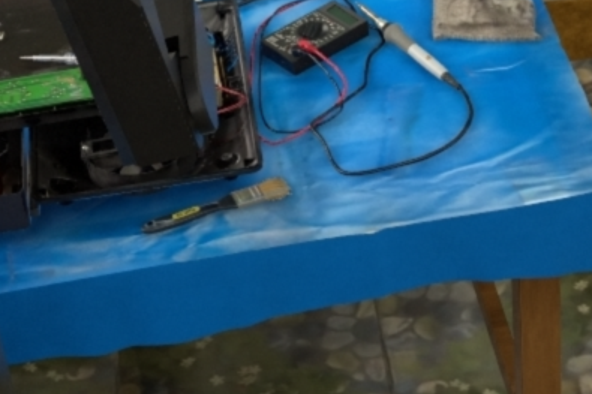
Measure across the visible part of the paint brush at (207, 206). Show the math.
Actual size: about 17.4 cm
Edge pixels: (142, 224), (285, 185)
Apparent size = sqrt((285 - 142)^2 + (224 - 185)^2) = 148 px
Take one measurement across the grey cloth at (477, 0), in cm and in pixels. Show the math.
Actual size: about 12.5 cm
Edge pixels: (433, 0), (531, 0)
Apparent size = 531 - 433 = 98 px
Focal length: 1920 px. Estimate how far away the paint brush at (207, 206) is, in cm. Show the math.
Depth = focal length * actual size / apparent size = 1920 * 17.4 / 148 = 225.7 cm
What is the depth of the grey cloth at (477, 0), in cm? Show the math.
Depth = focal length * actual size / apparent size = 1920 * 12.5 / 98 = 244.9 cm
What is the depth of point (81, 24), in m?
1.81
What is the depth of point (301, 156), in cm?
227.7
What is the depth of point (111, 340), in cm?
222.4
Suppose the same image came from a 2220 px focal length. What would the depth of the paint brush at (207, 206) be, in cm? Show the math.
Depth = focal length * actual size / apparent size = 2220 * 17.4 / 148 = 261.0 cm
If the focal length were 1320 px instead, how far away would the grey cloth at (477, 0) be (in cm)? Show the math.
Depth = focal length * actual size / apparent size = 1320 * 12.5 / 98 = 168.4 cm
